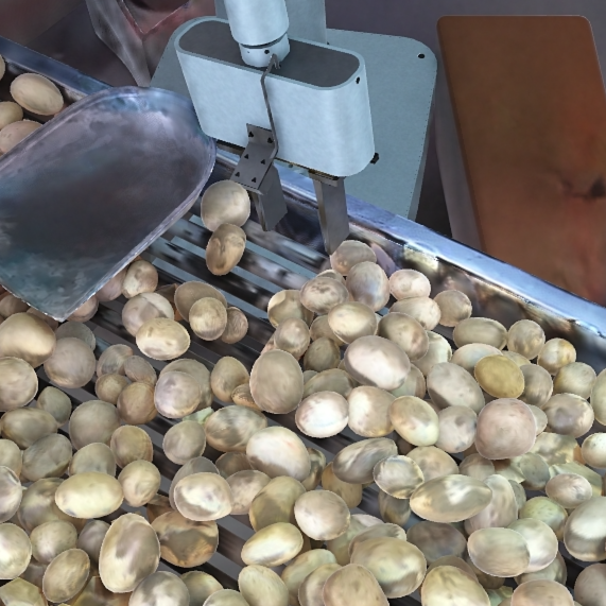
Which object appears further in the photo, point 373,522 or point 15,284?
point 15,284

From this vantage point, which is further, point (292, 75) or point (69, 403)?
point (69, 403)

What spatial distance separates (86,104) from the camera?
102.2 cm

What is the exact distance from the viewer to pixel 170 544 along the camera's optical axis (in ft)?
2.62

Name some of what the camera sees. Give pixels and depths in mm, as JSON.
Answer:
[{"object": "metal scoop", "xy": [63, 227], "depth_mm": 993}, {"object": "potato", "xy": [332, 291], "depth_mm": 948}]

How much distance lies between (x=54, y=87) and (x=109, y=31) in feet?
4.50

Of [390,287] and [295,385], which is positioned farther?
[390,287]

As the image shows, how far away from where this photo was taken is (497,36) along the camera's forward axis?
187.6cm

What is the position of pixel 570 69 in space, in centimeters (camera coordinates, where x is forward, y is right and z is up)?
(184.1, 46.1, 40.2)

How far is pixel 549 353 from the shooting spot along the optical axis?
0.92 metres

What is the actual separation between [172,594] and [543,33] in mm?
1401

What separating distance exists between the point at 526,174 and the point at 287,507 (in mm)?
1067

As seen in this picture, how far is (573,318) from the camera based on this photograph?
0.92 m

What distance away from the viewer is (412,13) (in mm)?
2508

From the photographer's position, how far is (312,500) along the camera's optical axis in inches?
31.46

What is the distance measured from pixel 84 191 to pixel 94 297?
0.382ft

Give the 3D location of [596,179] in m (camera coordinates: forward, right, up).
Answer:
(1.723, 0.474, 0.198)

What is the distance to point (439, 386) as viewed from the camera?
86.6 cm
